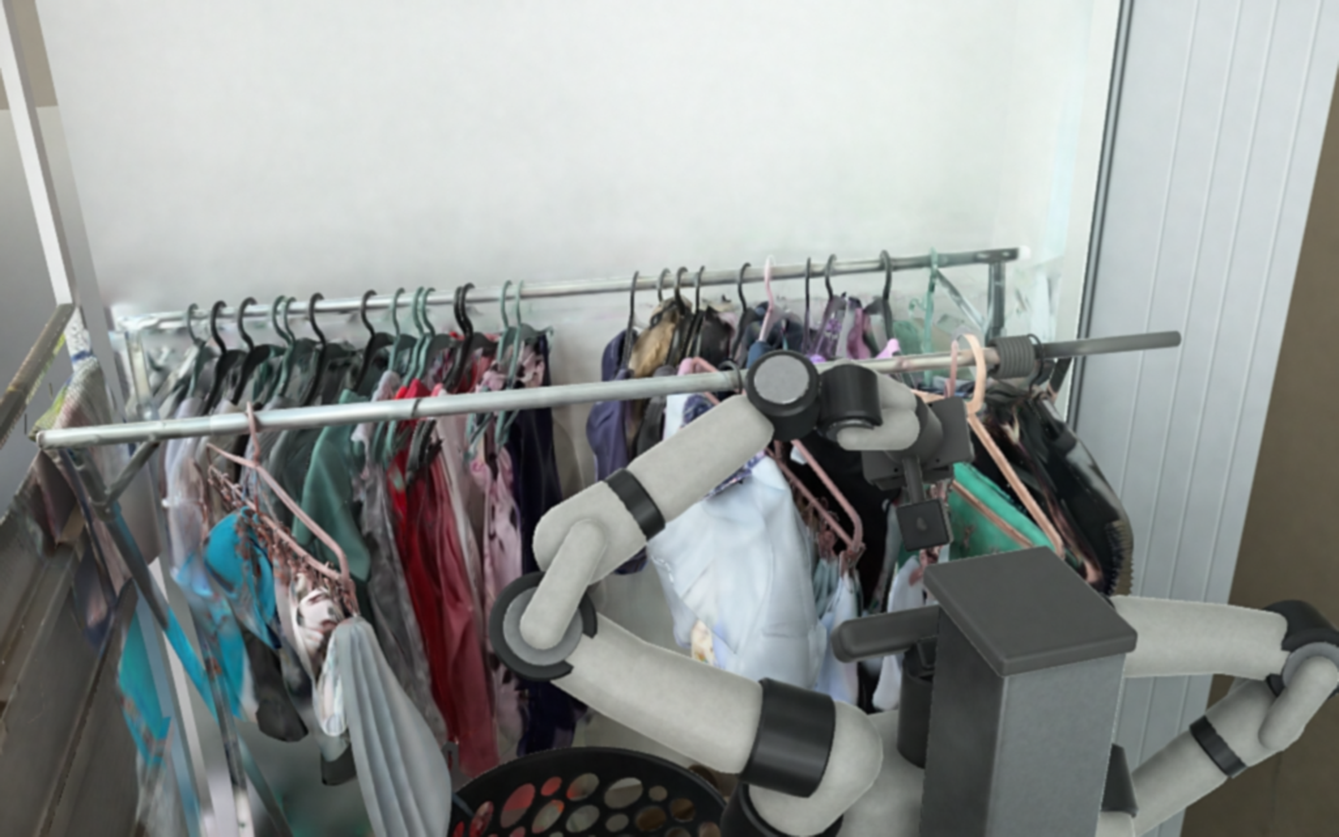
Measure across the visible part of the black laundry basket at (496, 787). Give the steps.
Real size ~ 34.6 cm
Edge pixels: (457, 791), (716, 791)
Apparent size = 716 - 457 = 259 px
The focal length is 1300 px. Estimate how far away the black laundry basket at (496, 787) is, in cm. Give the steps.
Depth = focal length * real size / apparent size = 1300 * 34.6 / 259 = 173.7 cm
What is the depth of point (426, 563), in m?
1.85
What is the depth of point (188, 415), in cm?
174.1
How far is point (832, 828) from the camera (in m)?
1.11
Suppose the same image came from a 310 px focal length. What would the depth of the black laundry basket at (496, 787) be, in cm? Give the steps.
Depth = focal length * real size / apparent size = 310 * 34.6 / 259 = 41.4 cm
